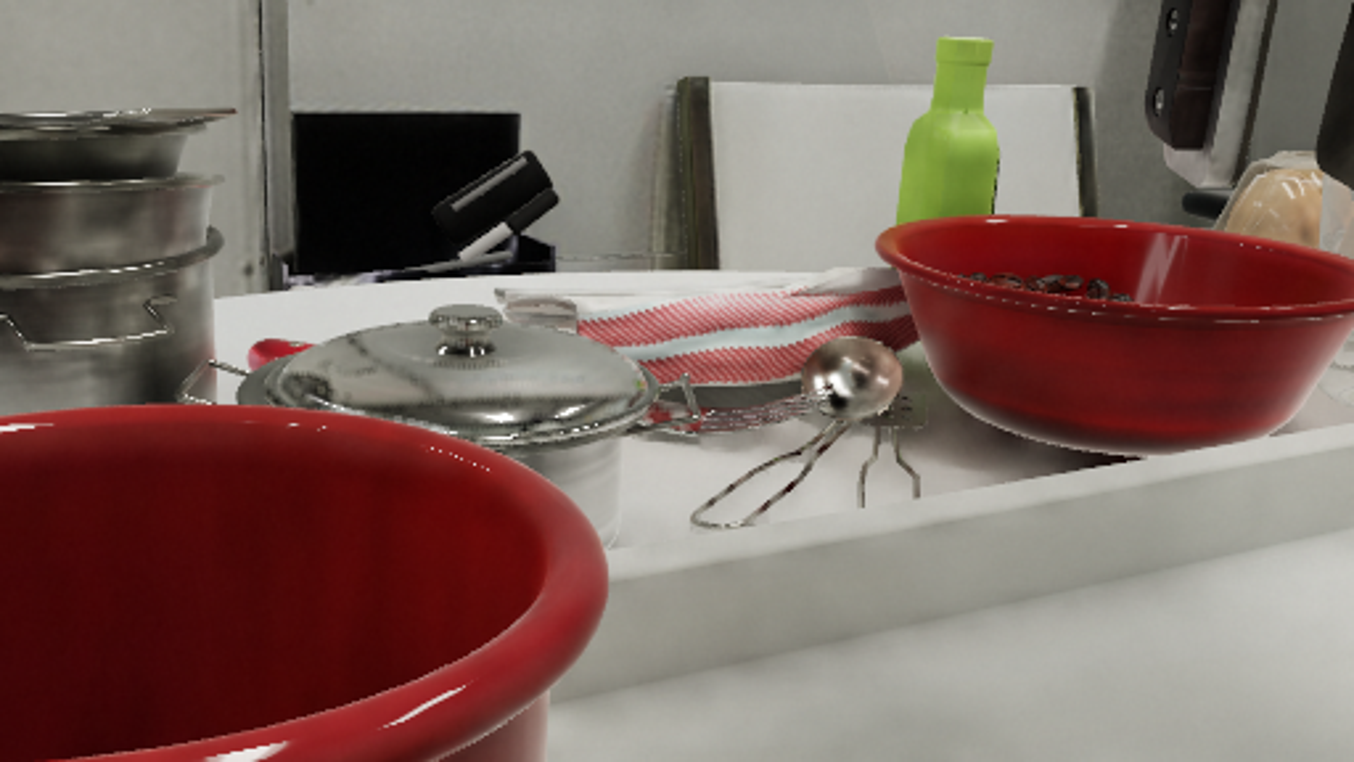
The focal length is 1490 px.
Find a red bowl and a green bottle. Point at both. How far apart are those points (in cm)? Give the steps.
Red bowl: at (1048, 371), depth ~ 44.1 cm
Green bottle: at (955, 141), depth ~ 57.0 cm
Difference across the image ~ 8.9 cm
Depth difference = 57.0 - 44.1 = 12.9 cm
Total distance = sqrt(difference across the image**2 + depth difference**2) = sqrt(8.9**2 + 12.9**2) = 15.7 cm
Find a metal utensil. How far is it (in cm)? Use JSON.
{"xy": [879, 379], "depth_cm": 48.9}
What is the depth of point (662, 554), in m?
0.293
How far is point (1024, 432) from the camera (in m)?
0.465
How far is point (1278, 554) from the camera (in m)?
0.378
